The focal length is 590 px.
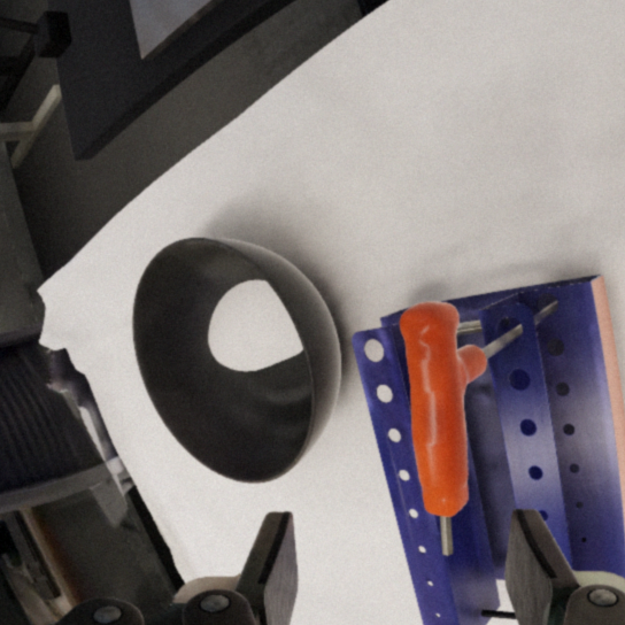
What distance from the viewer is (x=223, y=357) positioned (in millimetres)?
458

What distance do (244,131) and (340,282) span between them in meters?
0.135

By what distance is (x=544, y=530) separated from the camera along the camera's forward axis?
0.113 metres

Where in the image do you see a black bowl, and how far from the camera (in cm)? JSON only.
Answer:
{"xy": [260, 411], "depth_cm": 44.4}

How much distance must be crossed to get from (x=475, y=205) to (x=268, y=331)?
0.590 ft

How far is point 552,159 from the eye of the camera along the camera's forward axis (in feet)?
0.939

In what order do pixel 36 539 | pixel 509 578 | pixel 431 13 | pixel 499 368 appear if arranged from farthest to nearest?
pixel 36 539, pixel 431 13, pixel 499 368, pixel 509 578

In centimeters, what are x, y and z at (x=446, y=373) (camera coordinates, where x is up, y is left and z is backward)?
(-1.9, -4.2, -18.2)

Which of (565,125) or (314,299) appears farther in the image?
(314,299)

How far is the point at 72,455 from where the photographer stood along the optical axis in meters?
1.248

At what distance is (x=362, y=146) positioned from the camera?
355mm

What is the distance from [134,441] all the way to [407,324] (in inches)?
16.36

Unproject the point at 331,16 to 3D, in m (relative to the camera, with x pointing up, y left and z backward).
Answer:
(0.745, -0.030, -1.361)

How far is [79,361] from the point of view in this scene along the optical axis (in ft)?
1.763

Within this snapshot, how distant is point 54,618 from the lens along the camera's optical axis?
63.72 inches

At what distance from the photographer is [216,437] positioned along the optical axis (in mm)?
439

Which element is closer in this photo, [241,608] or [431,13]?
[241,608]

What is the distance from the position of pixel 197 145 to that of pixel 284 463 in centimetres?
151.5
